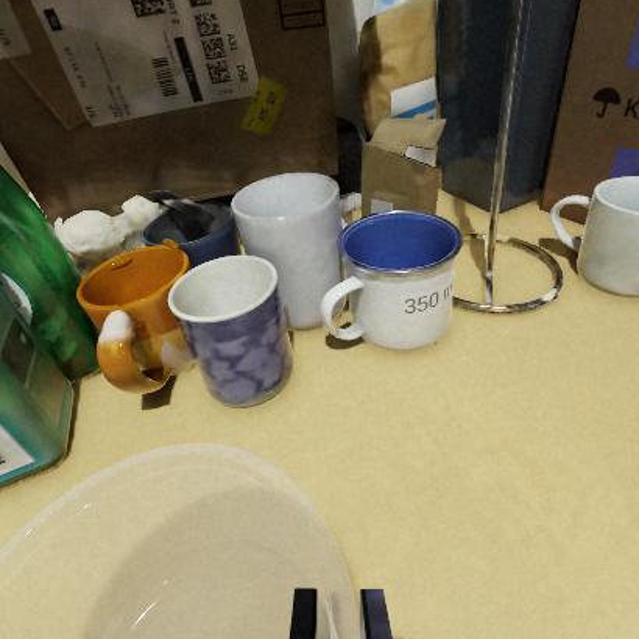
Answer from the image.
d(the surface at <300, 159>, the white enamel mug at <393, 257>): 147 mm
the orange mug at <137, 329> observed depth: 309 mm
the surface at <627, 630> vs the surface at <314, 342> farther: The surface at <314, 342>
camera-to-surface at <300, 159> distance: 420 mm
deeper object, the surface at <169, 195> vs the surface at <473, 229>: The surface at <473, 229>
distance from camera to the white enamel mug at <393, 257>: 388 mm
